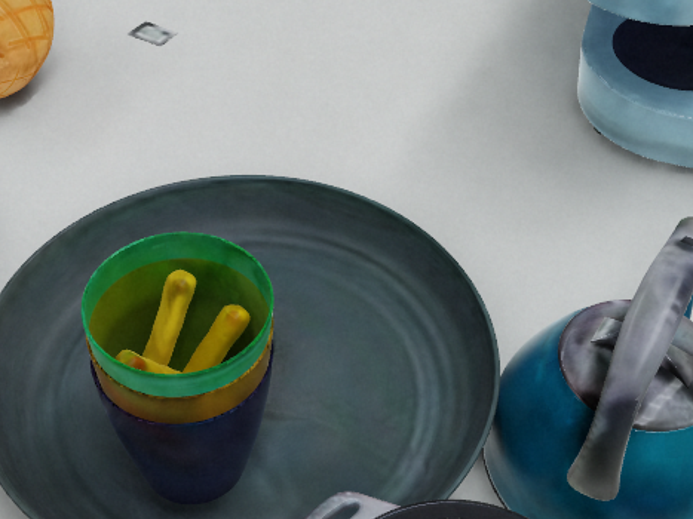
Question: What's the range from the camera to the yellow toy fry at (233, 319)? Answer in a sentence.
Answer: The depth of the yellow toy fry at (233, 319) is 49.3 cm.

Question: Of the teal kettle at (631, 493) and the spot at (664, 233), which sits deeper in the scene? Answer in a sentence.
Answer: Between the teal kettle at (631, 493) and the spot at (664, 233), the greater distance from the camera belongs to the spot at (664, 233).

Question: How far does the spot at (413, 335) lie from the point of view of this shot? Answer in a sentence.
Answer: From where the picture was taken, the spot at (413, 335) is about 61.1 cm away.

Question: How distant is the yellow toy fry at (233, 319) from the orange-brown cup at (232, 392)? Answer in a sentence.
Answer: Going straight from the orange-brown cup at (232, 392) to the yellow toy fry at (233, 319) covers 3.9 cm.

